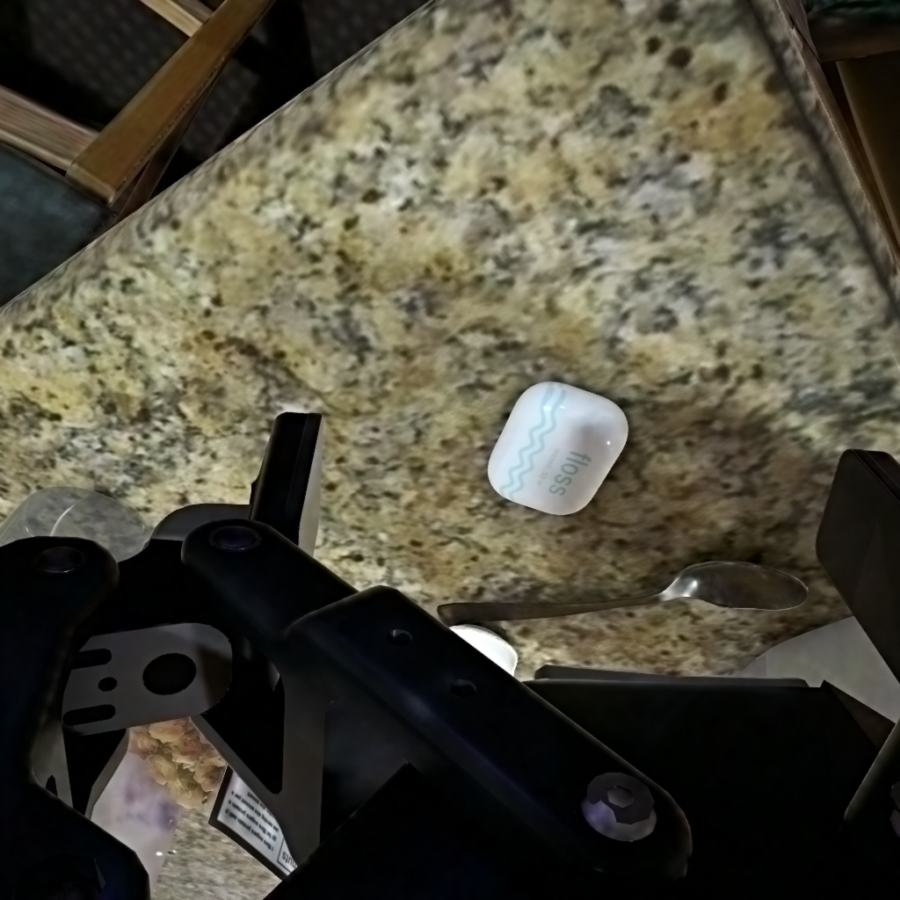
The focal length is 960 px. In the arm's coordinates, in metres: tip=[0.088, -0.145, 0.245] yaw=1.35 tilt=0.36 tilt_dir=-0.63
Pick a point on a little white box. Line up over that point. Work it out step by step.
Little white box: at (578, 446)
Spot straight below the gripper: (598, 87)
Offset right in the image ≈ 0.019 m (measured in the arm's xy plane; from this camera angle, the point appears left of the landing spot)
Offset up in the image ≈ -0.126 m
Image right, in the arm's axes = (cos(yaw), sin(yaw)) = (cos(1.35), sin(1.35)) = (0.219, 0.976)
Image up, in the arm's axes = (-sin(yaw), cos(yaw)) = (-0.976, 0.219)
Move = offset right · image right + offset up · image up = 0.019 · (0.219, 0.976) + (-0.126) · (-0.976, 0.219) = (0.127, -0.009) m
Goal = tip + move = (0.088, -0.145) + (0.127, -0.009) = (0.215, -0.154) m
Length of the move = √(0.127² + (-0.009)²) = 0.127 m
Lined up before moving (within 0.02 m)? 0.127 ≥ 0.02, so no
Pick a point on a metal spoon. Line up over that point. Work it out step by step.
Metal spoon: at (772, 587)
Spot straight below the gripper: (598, 87)
Offset right in the image ≈ 0.117 m
Offset up in the image ≈ -0.200 m
Image right, in the arm's axes = (cos(yaw), sin(yaw)) = (cos(1.35), sin(1.35)) = (0.219, 0.976)
Image up, in the arm's axes = (-sin(yaw), cos(yaw)) = (-0.976, 0.219)
Move = offset right · image right + offset up · image up = 0.117 · (0.219, 0.976) + (-0.200) · (-0.976, 0.219) = (0.221, 0.070) m
Goal = tip + move = (0.088, -0.145) + (0.221, 0.070) = (0.309, -0.075) m
Length of the move = √(0.221² + 0.070²) = 0.232 m
Lined up before moving (within 0.02 m)? 0.232 ≥ 0.02, so no
